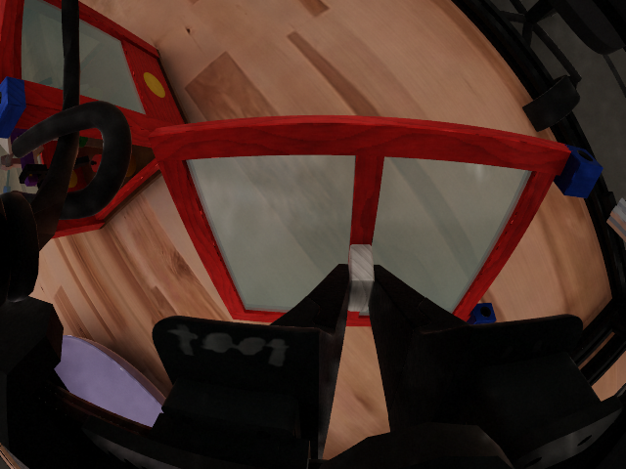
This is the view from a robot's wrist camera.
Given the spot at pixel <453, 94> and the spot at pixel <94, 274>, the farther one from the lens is the spot at pixel <94, 274>.
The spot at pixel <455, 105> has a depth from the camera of 18 cm.
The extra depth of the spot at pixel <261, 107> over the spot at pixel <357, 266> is 10 cm.
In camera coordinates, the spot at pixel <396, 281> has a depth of 9 cm.
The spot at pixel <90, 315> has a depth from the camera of 26 cm.
